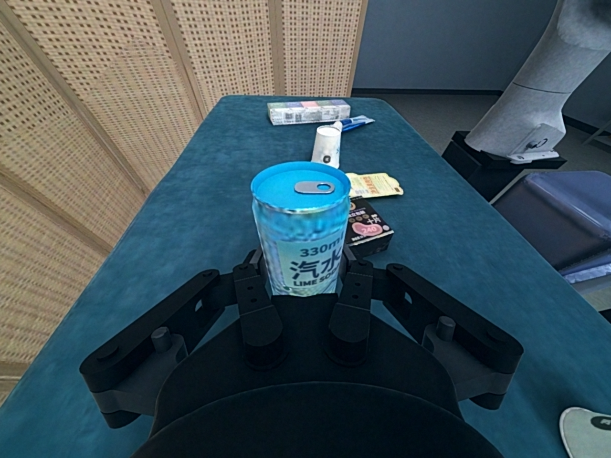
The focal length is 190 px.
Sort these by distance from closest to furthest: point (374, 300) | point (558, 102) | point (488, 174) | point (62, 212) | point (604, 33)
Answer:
point (374, 300), point (604, 33), point (558, 102), point (488, 174), point (62, 212)

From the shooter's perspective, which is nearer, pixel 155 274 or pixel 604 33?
pixel 155 274

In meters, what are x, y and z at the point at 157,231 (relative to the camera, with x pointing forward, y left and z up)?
(0.319, 0.252, -0.004)

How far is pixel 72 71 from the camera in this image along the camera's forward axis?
2.495 feet

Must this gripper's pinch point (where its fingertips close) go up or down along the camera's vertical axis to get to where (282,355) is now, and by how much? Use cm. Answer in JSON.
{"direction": "down", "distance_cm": 1.7}

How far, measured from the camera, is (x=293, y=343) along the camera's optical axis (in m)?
0.062

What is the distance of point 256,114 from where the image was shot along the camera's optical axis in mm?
666

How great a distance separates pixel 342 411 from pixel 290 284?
9.6 centimetres

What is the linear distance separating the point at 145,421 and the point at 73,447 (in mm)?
56

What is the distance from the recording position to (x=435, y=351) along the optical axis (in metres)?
0.065

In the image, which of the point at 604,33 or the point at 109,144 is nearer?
the point at 604,33

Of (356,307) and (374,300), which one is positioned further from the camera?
(374,300)

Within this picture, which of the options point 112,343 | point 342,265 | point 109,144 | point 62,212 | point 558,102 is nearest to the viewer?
point 112,343

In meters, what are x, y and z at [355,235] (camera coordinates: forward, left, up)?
(0.269, -0.072, -0.010)

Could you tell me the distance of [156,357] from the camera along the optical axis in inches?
2.57

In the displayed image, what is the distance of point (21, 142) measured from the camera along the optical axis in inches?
24.29

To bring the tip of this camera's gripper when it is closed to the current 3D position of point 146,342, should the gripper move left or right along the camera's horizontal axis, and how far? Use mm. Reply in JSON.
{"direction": "left", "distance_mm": 52}

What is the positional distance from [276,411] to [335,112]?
748 mm

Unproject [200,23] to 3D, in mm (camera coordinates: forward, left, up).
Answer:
(804, 450, 885)

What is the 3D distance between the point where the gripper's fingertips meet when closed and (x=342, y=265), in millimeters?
37

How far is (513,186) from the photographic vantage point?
18.28 inches

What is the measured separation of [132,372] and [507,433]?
31.4 cm

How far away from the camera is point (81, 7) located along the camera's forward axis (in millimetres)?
665

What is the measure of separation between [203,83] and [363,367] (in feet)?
4.204

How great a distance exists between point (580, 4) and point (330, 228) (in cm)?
68.7

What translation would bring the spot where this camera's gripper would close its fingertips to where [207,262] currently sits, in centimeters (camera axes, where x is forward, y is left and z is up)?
(13.2, 14.7, -3.0)

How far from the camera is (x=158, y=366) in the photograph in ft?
0.204
